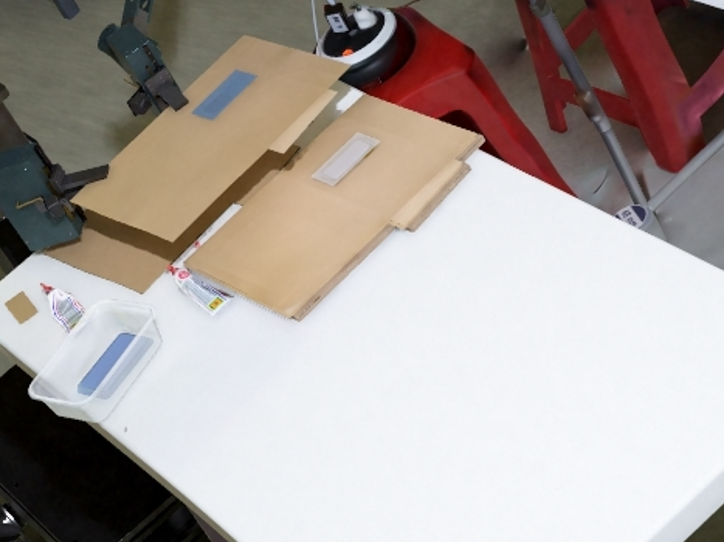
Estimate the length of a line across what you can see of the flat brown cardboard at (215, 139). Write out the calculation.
Actual span ~ 35.9 cm
Opposite edges: (127, 224), (307, 52)
Apparent span = sqrt((307 - 127)**2 + (224 - 52)**2) = 249 px
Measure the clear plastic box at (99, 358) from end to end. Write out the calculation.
Actual span ~ 18.3 cm
Opposite edges: (58, 414), (142, 303)
Apparent span = sqrt((142 - 58)**2 + (414 - 303)**2) = 139 px
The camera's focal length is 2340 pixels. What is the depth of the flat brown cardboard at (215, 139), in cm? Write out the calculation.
Distance from the camera = focal length * actual span / apparent span = 2340 * 35.9 / 249 = 337.4 cm
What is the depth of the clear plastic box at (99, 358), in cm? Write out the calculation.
Distance from the camera = focal length * actual span / apparent span = 2340 * 18.3 / 139 = 308.1 cm
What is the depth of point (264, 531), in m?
2.727
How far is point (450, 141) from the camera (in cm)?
312.3
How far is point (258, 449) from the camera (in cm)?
284.5
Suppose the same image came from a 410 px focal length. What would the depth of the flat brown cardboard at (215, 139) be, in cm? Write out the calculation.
Distance from the camera = focal length * actual span / apparent span = 410 * 35.9 / 249 = 59.1 cm
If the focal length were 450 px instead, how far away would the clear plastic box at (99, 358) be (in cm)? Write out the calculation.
Distance from the camera = focal length * actual span / apparent span = 450 * 18.3 / 139 = 59.2 cm
